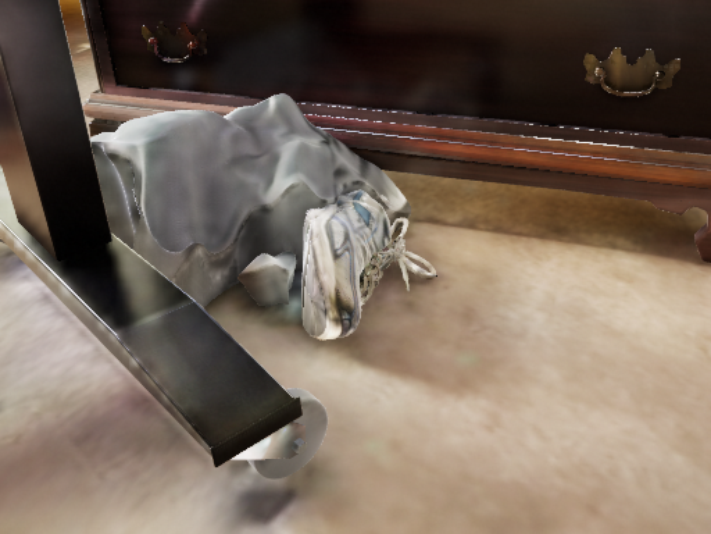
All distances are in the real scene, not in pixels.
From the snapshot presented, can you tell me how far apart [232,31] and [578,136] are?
44.9 centimetres

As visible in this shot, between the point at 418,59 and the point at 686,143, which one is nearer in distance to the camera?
the point at 686,143

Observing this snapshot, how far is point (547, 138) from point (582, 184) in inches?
2.67

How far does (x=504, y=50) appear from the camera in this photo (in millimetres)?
819

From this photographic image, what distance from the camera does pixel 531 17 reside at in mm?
791

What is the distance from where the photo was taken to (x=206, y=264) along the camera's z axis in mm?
781

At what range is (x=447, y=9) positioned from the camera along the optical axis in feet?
2.675

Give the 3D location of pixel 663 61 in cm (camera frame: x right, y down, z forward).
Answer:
(32.9, -21.9, 77.0)

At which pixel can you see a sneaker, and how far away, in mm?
(356,216), 798 mm

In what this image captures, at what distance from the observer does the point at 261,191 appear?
79.3 cm

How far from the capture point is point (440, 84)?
0.863 m

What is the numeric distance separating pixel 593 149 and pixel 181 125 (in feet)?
1.534

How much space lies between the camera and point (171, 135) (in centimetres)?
77.2

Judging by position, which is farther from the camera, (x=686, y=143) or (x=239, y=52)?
(x=239, y=52)

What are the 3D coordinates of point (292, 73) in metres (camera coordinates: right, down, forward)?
(-0.081, -0.247, 0.920)

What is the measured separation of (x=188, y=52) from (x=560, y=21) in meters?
0.476

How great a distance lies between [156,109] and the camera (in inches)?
39.37

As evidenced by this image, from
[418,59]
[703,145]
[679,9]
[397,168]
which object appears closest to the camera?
[679,9]
